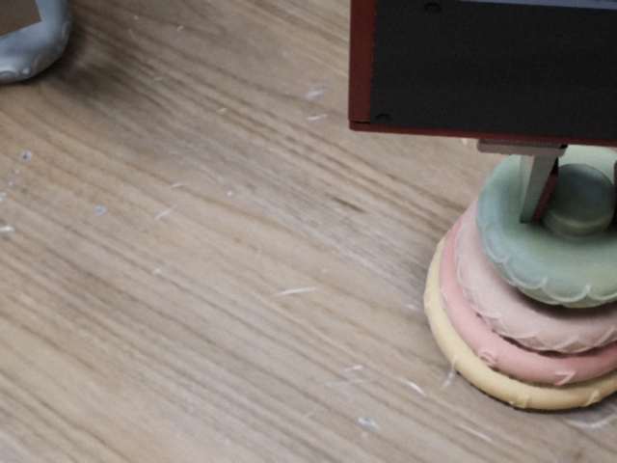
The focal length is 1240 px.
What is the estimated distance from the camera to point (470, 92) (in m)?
0.322

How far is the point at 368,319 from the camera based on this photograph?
0.504 metres

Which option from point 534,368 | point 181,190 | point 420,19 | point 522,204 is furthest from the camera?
point 181,190

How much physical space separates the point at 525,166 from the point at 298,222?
5.56 inches

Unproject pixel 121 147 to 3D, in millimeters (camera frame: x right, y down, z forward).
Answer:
(-83, -38, 549)

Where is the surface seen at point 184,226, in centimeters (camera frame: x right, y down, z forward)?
(-5.3, -0.2, 52.8)

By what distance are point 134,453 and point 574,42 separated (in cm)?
25.8

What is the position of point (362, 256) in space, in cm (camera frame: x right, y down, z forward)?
(2.3, 1.0, 51.9)

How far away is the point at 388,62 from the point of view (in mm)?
311

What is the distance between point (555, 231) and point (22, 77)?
0.264m

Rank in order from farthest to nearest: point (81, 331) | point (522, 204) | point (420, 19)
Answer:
point (81, 331) → point (522, 204) → point (420, 19)

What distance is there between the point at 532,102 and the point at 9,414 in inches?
10.23

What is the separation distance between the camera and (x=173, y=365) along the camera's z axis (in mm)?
494

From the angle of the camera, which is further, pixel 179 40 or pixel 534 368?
pixel 179 40

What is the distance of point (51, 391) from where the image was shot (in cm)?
48.9

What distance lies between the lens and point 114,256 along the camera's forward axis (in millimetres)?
520

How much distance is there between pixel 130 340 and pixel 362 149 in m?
0.134

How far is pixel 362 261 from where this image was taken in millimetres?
518

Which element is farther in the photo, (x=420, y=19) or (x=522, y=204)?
(x=522, y=204)

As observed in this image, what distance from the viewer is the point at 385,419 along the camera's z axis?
48.1 centimetres

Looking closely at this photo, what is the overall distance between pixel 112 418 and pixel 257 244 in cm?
9.6

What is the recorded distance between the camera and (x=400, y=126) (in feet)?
1.131

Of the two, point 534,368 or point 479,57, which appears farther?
point 534,368
